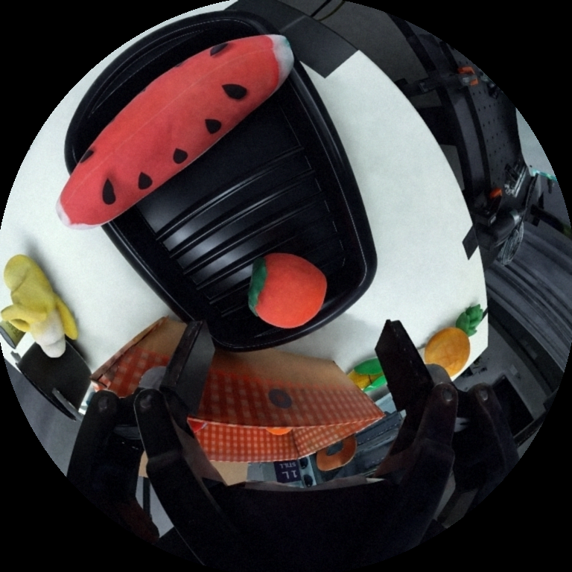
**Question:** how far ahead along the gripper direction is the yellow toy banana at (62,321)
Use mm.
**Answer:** 6 mm

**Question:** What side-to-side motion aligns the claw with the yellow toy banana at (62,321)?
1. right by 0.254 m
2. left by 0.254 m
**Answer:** 2

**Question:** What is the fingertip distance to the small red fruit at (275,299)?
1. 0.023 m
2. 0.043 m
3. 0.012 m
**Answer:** 1

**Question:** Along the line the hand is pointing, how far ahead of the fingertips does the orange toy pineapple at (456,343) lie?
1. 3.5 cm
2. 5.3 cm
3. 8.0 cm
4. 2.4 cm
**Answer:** 3

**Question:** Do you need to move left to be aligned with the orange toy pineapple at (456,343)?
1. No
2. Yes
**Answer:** 1

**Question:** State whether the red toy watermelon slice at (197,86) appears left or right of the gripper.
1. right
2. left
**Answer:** 2

